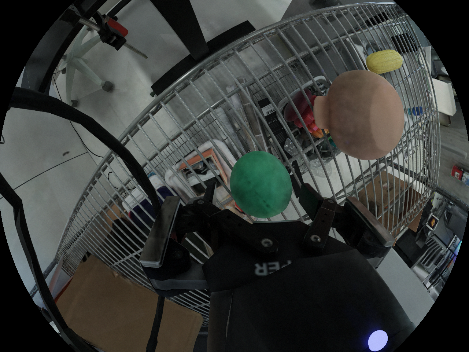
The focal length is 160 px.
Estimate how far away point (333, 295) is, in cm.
2.6
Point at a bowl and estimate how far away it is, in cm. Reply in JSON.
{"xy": [346, 113], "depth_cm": 13.3}
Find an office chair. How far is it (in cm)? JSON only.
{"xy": [85, 70], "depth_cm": 52.8}
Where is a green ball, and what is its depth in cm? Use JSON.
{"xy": [252, 193], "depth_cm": 14.2}
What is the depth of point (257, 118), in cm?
66.8
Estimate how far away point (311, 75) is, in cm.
14.9
